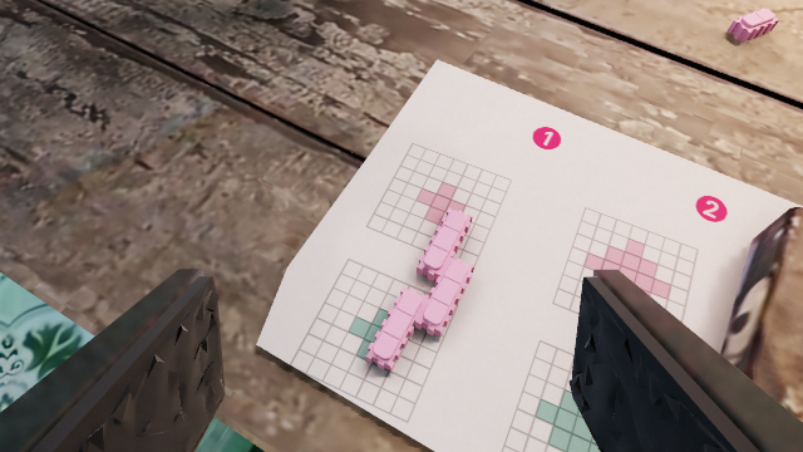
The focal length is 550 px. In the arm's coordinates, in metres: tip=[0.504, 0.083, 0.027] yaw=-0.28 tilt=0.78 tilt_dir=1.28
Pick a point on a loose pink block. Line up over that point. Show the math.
Loose pink block: pixel (767, 24)
Going straight down, the gripper lands at: (397, 403)
Offset right in the image: about 0.136 m
Offset up in the image: about 0.135 m
Image right, in the arm's axes = (cos(yaw), sin(yaw)) = (cos(-0.28), sin(-0.28)) = (0.961, -0.276)
Image up, in the arm's axes = (-sin(yaw), cos(yaw)) = (0.276, 0.961)
Move = offset right * image right + offset up * image up = 0.136 * (0.961, -0.276) + 0.135 * (0.276, 0.961) = (0.168, 0.092) m
Goal = tip + move = (0.504, 0.083) + (0.168, 0.092) = (0.672, 0.175) m
Length of the move = sqrt(0.168^2 + 0.092^2) = 0.192 m
Lined up to begin with (within 0.02 m)? 0.192 >= 0.02, so no
